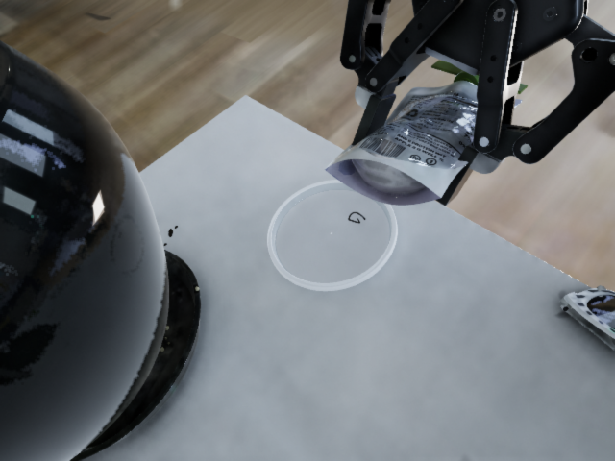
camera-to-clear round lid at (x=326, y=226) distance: 36.7 centimeters
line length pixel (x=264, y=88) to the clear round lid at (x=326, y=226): 131.2 centimeters
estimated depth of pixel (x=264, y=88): 154.6 centimeters
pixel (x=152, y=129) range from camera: 155.2 centimeters
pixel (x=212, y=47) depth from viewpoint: 182.1 centimeters
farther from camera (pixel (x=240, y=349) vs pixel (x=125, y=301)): pixel (x=240, y=349)
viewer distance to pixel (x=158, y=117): 158.9 centimeters
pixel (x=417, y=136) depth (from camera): 22.3 centimeters
